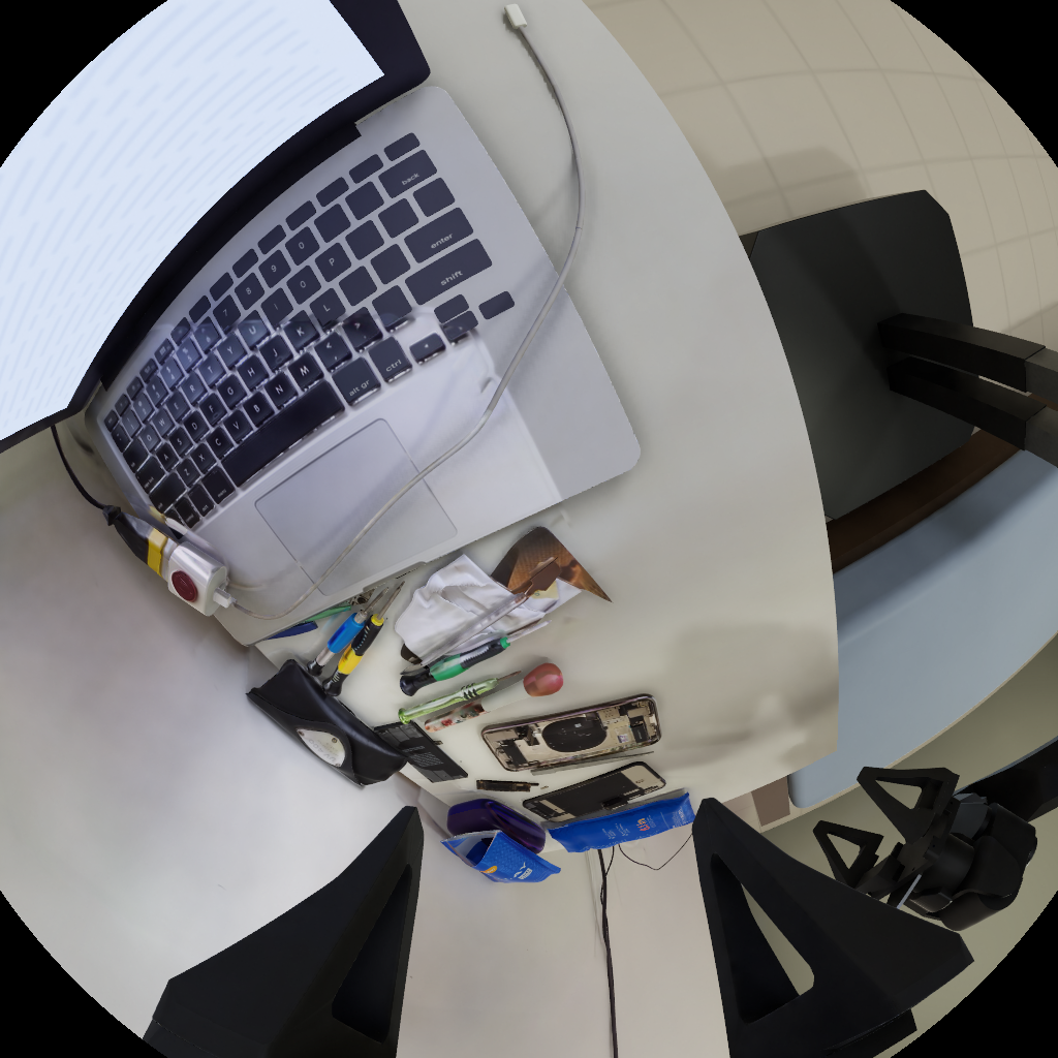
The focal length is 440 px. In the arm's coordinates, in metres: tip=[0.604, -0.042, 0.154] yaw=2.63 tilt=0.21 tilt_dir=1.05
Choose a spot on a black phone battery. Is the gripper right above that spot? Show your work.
Black phone battery: at (426, 758)
Going straight down, the gripper lands at: (543, 508)
Offset right in the picture ≈ -0.106 m
Offset up in the picture ≈ -0.258 m
Picture right, in the arm's axes = (cos(yaw), sin(yaw)) = (cos(2.63), sin(2.63)) = (-0.872, 0.490)
Picture up, in the arm's axes = (-sin(yaw), cos(yaw)) = (-0.490, -0.872)
Move = offset right × picture right + offset up × picture up = -0.106 × (-0.872, 0.490) + (-0.258) × (-0.490, -0.872) = (0.219, 0.173) m
Target = tip + move = (0.604, -0.042) + (0.219, 0.173) = (0.823, 0.131) m
Length of the move = √(0.219² + 0.173²) = 0.279 m
Lined up (within 0.02 m)? 0.279 ≥ 0.02, so no
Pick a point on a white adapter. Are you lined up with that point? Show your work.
White adapter: at (196, 565)
Going straight down, the gripper lands at: (543, 508)
Offset right in the picture ≈ -0.226 m
Offset up in the picture ≈ -0.020 m
Picture right, in the arm's axes = (cos(yaw), sin(yaw)) = (cos(2.63), sin(2.63)) = (-0.872, 0.490)
Picture up, in the arm's axes = (-sin(yaw), cos(yaw)) = (-0.490, -0.872)
Move = offset right × picture right + offset up × picture up = -0.226 × (-0.872, 0.490) + (-0.020) × (-0.490, -0.872) = (0.207, -0.093) m
Target = tip + move = (0.604, -0.042) + (0.207, -0.093) = (0.811, -0.135) m
Length of the move = √(0.207² + (-0.093)²) = 0.227 m
Lined up (within 0.02 m)? 0.227 ≥ 0.02, so no
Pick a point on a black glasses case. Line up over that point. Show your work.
Black glasses case: at (354, 749)
Going straight down, the gripper lands at: (543, 508)
Offset right in the picture ≈ -0.164 m
Offset up in the picture ≈ -0.223 m
Picture right, in the arm's axes = (cos(yaw), sin(yaw)) = (cos(2.63), sin(2.63)) = (-0.872, 0.490)
Picture up, in the arm's axes = (-sin(yaw), cos(yaw)) = (-0.490, -0.872)
Move = offset right × picture right + offset up × picture up = -0.164 × (-0.872, 0.490) + (-0.223) × (-0.490, -0.872) = (0.252, 0.114) m
Target = tip + move = (0.604, -0.042) + (0.252, 0.114) = (0.856, 0.072) m
Length of the move = √(0.252² + 0.114²) = 0.277 m
Lined up before moving (within 0.02 m)? 0.277 ≥ 0.02, so no
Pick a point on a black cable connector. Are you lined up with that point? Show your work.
Black cable connector: at (139, 536)
Going straight down, the gripper lands at: (543, 508)
Offset right in the picture ≈ -0.275 m
Offset up in the picture ≈ 0.002 m
Picture right, in the arm's axes = (cos(yaw), sin(yaw)) = (cos(2.63), sin(2.63)) = (-0.872, 0.490)
Picture up, in the arm's axes = (-sin(yaw), cos(yaw)) = (-0.490, -0.872)
Move = offset right × picture right + offset up × picture up = -0.275 × (-0.872, 0.490) + 0.002 × (-0.490, -0.872) = (0.239, -0.136) m
Target = tip + move = (0.604, -0.042) + (0.239, -0.136) = (0.843, -0.178) m
Length of the move = √(0.239² + (-0.136)²) = 0.275 m
Lined up (within 0.02 m)? 0.275 ≥ 0.02, so no
